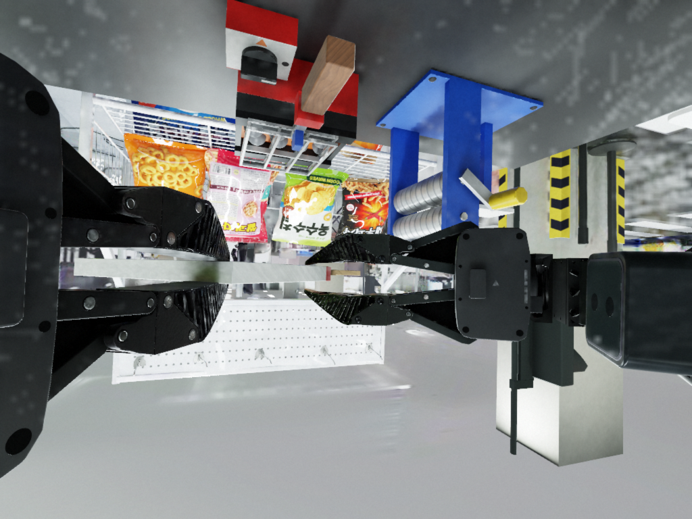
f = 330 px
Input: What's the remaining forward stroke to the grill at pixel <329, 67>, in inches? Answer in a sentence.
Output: The approach depth from the fingertips to the grill at pixel <329, 67> is about 2.1 inches.
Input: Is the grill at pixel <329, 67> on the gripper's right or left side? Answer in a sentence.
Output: Relative to my fingers, the grill at pixel <329, 67> is on my right.
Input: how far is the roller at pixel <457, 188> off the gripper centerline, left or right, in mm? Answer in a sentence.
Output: The left/right displacement of the roller at pixel <457, 188> relative to the tool tip is 197 millimetres to the right.
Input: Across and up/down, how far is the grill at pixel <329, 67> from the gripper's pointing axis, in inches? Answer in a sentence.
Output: Move the gripper 2.3 inches to the right and 6.2 inches up.
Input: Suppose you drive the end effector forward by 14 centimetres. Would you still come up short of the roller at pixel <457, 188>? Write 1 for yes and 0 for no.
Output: 1
